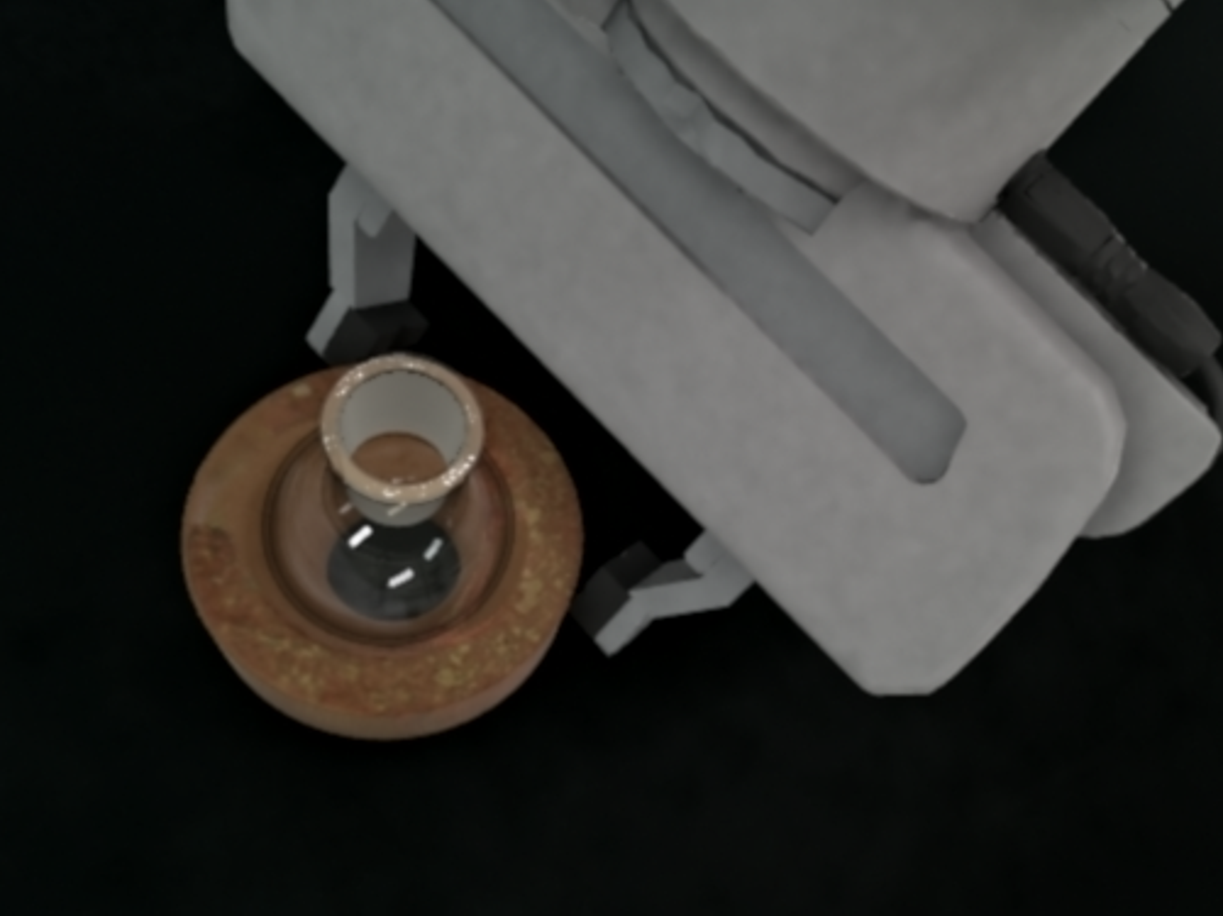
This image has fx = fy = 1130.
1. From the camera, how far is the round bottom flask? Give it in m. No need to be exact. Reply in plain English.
In this image, the depth of the round bottom flask is roughly 0.25 m.
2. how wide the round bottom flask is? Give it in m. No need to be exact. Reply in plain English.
To fit around the round bottom flask, the fingers should spread 0.05 m.
